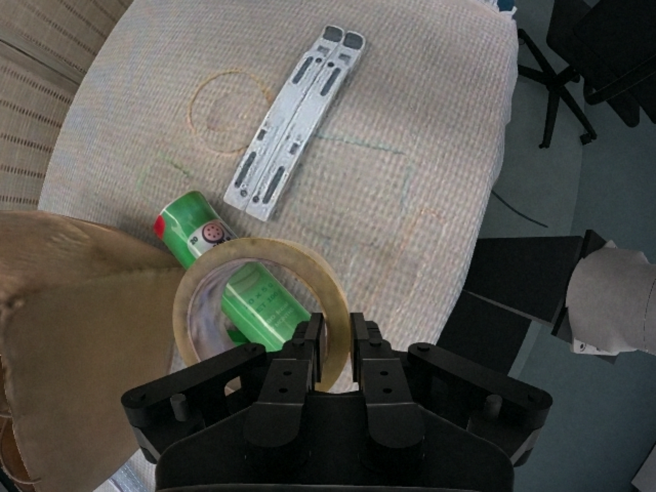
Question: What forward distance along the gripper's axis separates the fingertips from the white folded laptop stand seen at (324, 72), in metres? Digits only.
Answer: 0.200

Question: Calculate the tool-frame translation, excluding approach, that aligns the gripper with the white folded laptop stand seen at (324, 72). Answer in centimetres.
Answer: left by 1.7, then up by 24.1

